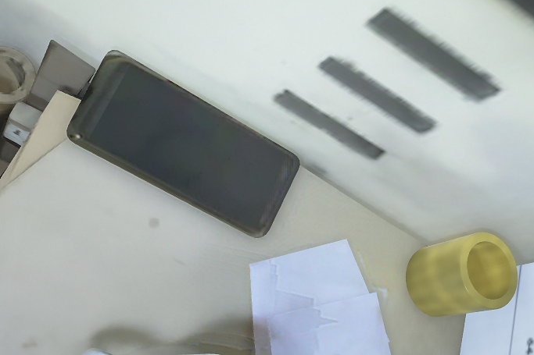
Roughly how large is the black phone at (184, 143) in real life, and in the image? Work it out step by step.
Physical span ≈ 17.6 cm
Edges: (86, 91), (285, 196)
Span in pixels = √((285 - 86)² + (196 - 91)²) = 225 px
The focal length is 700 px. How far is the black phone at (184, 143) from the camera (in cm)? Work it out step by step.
Distance from the camera = focal length · physical span / span in pixels = 700 · 17.6 / 225 = 54.8 cm
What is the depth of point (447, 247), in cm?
58.8
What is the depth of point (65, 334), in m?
0.47
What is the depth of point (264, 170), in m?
0.57
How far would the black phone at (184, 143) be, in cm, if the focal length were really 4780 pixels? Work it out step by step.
Distance from the camera = focal length · physical span / span in pixels = 4780 · 17.6 / 225 = 373.9 cm
